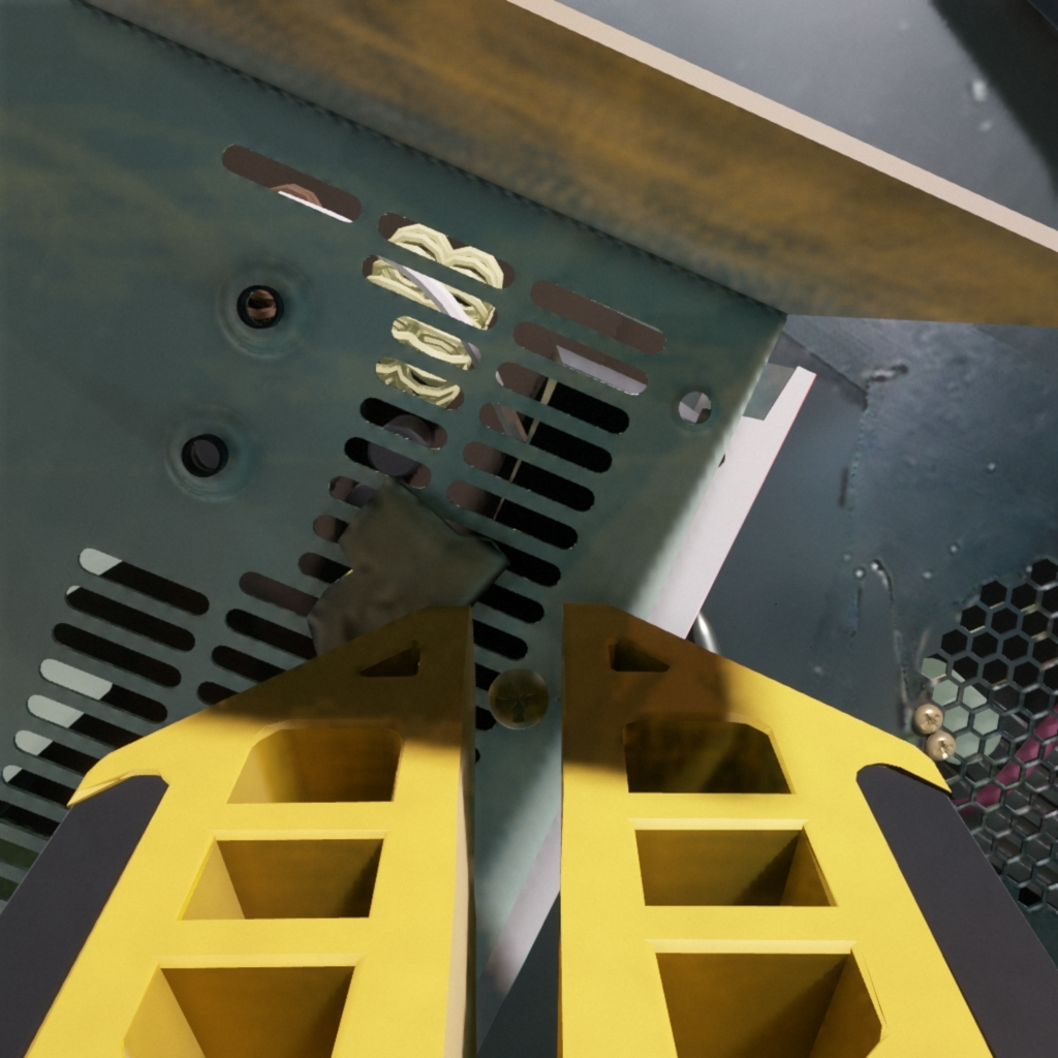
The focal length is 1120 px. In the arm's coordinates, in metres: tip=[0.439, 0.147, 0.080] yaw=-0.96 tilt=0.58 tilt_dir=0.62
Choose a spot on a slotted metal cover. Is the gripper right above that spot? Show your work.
Slotted metal cover: pixel (97, 246)
Where the gripper would land: (523, 551)
Gap right in the image ≈ -0.048 m
Gap up in the image ≈ 0.036 m
Image right, in the arm's axes = (cos(yaw), sin(yaw)) = (cos(-0.96), sin(-0.96)) = (0.574, -0.819)
Image up, in the arm's axes = (-sin(yaw), cos(yaw)) = (0.819, 0.574)
Move = gap right × image right + gap up × image up = -0.048 × (0.574, -0.819) + 0.036 × (0.819, 0.574) = (0.002, 0.060) m
Target = tip + move = (0.439, 0.147) + (0.002, 0.060) = (0.441, 0.207) m
Length of the move = √(0.002² + 0.060²) = 0.060 m
Lined up (within 0.02 m)? 0.060 ≥ 0.02, so no
